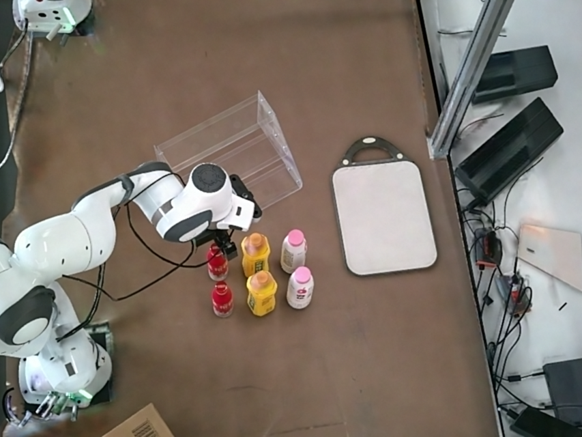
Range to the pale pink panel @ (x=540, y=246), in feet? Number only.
7.9
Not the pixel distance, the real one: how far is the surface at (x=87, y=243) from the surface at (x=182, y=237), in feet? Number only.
0.8
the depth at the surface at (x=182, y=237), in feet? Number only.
6.0
